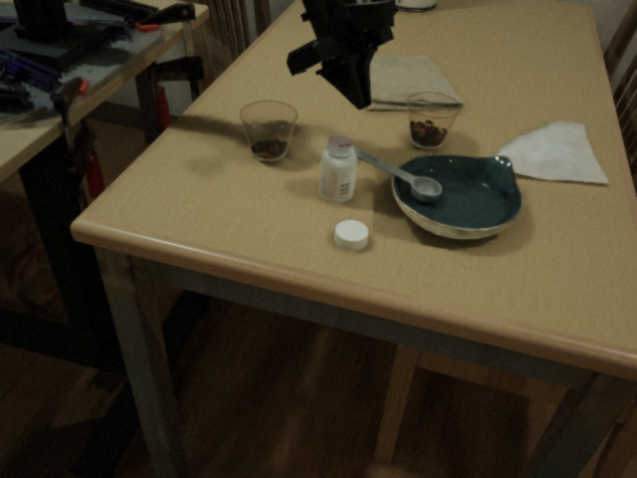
Distance from camera to the point at <579, 168> minus distance to the white bottle cap at <354, 239>: what is it? Say it as you would aloud.
=> Eighteen centimetres
How distant is the white napkin at <563, 153> from the point at <380, 75>? Say it as you would aloud.
=> Thirty-eight centimetres
How far back from the lens is the grey spoon at <428, 193>? Say it as you would aloud.
=> Eighty-three centimetres
How far from the camera would you say the white napkin at <563, 153> is? Say it as you would aloud.
=> Ninety-five centimetres
What distance separates the blue bowl at <478, 185> from the point at <329, 365>? Say it as you would aloud.
=> Eighty-three centimetres
Is the point at <380, 75> more than 50 centimetres from where the picture was taken?
=> Yes
checking depth order, the point at <436, 211> or the point at <329, 365> nearer the camera?
=> The point at <436, 211>
Depth estimate for the blue bowl at <478, 185>, please. Say it as you would aloud.
=> Eighty-six centimetres
